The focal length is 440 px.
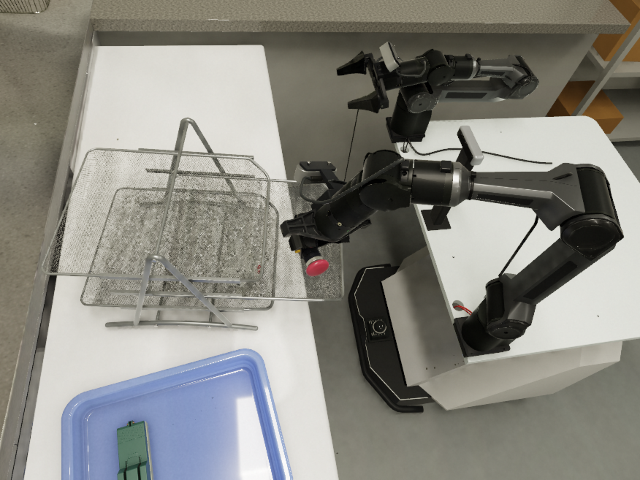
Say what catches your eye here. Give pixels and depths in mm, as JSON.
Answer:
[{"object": "silver mesh rack", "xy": [168, 200], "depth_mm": 692}, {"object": "green electrical component", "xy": [136, 459], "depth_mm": 708}]

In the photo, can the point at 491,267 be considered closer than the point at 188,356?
No

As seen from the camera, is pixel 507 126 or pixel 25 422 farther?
pixel 507 126

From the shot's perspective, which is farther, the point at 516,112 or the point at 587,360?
the point at 516,112

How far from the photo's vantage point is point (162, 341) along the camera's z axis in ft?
2.764

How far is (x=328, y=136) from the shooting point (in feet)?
6.051

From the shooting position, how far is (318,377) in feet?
2.726

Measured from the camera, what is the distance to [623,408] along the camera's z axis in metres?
1.638

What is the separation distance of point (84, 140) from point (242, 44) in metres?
0.604

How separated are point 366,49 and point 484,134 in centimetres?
55.0

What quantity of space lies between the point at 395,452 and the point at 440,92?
1157mm

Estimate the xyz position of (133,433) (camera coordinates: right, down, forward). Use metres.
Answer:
(-0.298, 0.310, 0.727)

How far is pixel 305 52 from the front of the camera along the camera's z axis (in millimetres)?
1489

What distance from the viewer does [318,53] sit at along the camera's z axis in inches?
59.14

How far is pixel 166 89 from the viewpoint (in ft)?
4.001

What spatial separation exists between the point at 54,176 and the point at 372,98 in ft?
2.247

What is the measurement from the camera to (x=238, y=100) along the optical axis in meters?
1.222

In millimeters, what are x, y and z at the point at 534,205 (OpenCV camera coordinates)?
(261, -42, 528)
